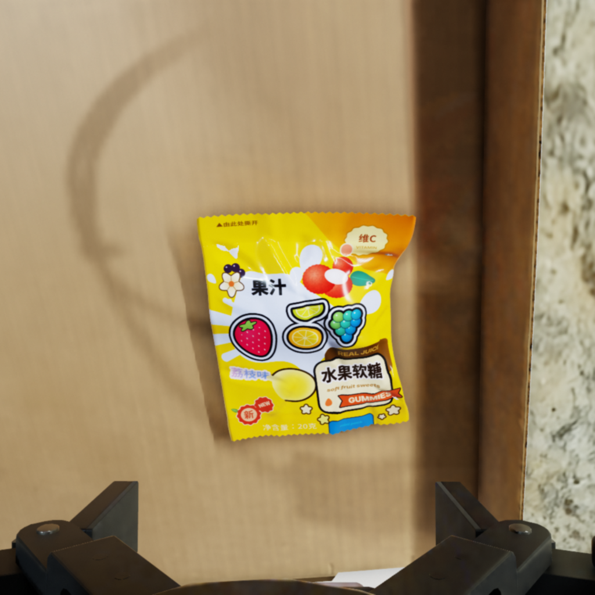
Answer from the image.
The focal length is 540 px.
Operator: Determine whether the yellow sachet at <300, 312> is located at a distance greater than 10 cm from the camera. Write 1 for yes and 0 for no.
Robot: 1
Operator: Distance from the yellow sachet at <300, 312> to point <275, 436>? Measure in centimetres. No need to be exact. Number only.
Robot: 8
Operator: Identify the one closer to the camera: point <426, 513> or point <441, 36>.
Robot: point <441, 36>
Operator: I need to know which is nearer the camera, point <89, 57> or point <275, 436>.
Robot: point <89, 57>
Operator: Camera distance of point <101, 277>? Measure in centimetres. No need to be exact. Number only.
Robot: 25
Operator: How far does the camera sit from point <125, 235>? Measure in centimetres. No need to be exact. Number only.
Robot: 24
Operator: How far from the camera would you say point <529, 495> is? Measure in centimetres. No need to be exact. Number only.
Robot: 28
